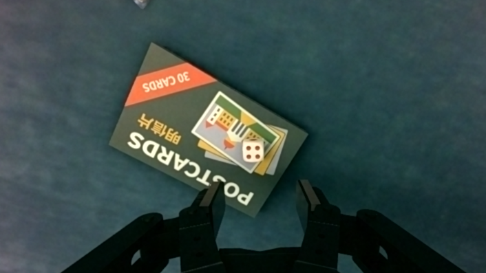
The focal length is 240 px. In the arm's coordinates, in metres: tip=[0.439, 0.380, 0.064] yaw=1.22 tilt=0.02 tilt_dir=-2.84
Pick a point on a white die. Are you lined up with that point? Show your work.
White die: pixel (253, 153)
Going straight down, the gripper lands at: (261, 168)
Gap right in the image ≈ -0.005 m
Gap up in the image ≈ 0.019 m
Image right, in the arm's axes = (cos(yaw), sin(yaw)) = (cos(1.22), sin(1.22)) = (0.344, 0.939)
Image up, in the arm's axes = (-sin(yaw), cos(yaw)) = (-0.939, 0.344)
Move = gap right × image right + gap up × image up = -0.005 × (0.344, 0.939) + 0.019 × (-0.939, 0.344) = (-0.020, 0.002) m
Target = tip + move = (0.439, 0.380) + (-0.020, 0.002) = (0.419, 0.382) m
Length of the move = √((-0.020)² + 0.002²) = 0.02010 m
Lined up (within 0.02 m)? 0.02010 ≥ 0.02, so no
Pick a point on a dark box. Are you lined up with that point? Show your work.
Dark box: pixel (201, 114)
Going straight down, the gripper lands at: (261, 168)
Gap right in the image ≈ -0.049 m
Gap up in the image ≈ 0.048 m
Image right, in the arm's axes = (cos(yaw), sin(yaw)) = (cos(1.22), sin(1.22)) = (0.344, 0.939)
Image up, in the arm's axes = (-sin(yaw), cos(yaw)) = (-0.939, 0.344)
Move = gap right × image right + gap up × image up = -0.049 × (0.344, 0.939) + 0.048 × (-0.939, 0.344) = (-0.062, -0.029) m
Target = tip + move = (0.439, 0.380) + (-0.062, -0.029) = (0.377, 0.351) m
Length of the move = √((-0.062)² + (-0.029)²) = 0.068 m
Lined up (within 0.02 m)? 0.068 ≥ 0.02, so no
